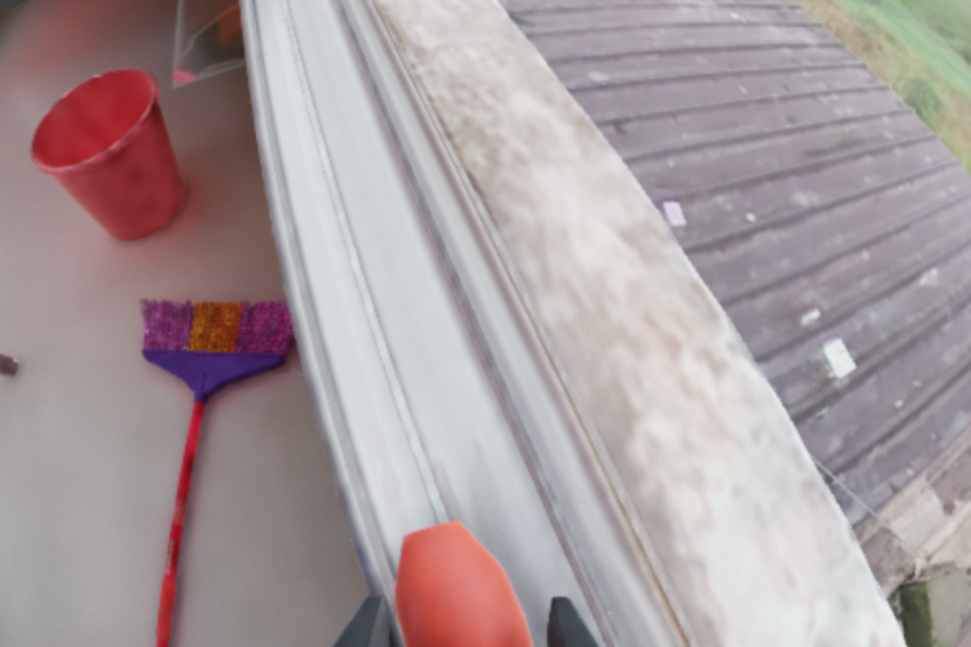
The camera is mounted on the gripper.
| the surface at [365, 16] horizontal offset from tool tip (centimeters; positive means left) | 6.1 |
| the surface at [357, 314] vertical misalignment, end effector frame (centimeters; count down as positive) | -1.9 |
| required lateral move for the surface at [357, 314] | left |
| sideways alignment to the surface at [370, 578] (centimeters; positive means left) | 2.3 |
| vertical aim offset for the surface at [365, 16], gripper frame (centimeters; positive means down) | -12.5 |
